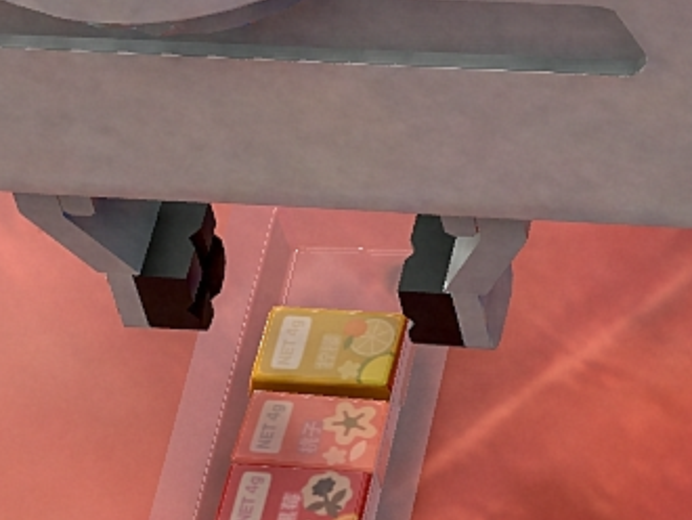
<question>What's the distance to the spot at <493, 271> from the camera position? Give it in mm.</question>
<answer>810</answer>
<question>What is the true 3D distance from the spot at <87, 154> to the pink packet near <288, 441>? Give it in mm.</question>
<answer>76</answer>
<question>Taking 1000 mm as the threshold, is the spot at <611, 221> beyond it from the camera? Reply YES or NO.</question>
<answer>NO</answer>
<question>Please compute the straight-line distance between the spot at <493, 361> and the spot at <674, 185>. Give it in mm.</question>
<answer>96</answer>
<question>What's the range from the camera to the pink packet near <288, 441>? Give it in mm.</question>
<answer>843</answer>
